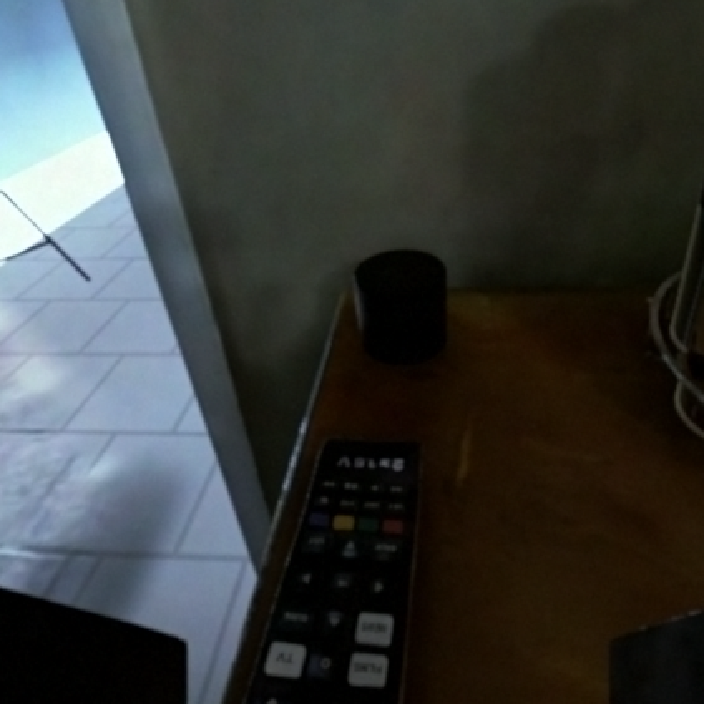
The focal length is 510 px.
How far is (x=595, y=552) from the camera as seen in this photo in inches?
8.10

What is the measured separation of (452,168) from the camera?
1.039 feet

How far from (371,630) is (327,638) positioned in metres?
0.013

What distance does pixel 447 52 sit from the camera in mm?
267

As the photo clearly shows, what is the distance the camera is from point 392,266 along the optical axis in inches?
11.54

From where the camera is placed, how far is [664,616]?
0.186 metres

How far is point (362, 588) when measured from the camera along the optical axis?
0.184 meters

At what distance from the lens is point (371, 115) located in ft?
0.992

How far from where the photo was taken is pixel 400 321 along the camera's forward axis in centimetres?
27.9

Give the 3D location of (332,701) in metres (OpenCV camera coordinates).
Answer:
(0.000, 0.086, 0.163)

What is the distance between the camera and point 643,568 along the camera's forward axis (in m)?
0.198

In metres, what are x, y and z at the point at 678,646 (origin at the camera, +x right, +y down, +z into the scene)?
(0.043, 0.034, 0.069)

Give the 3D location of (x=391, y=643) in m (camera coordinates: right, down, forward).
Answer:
(0.016, 0.077, 0.171)
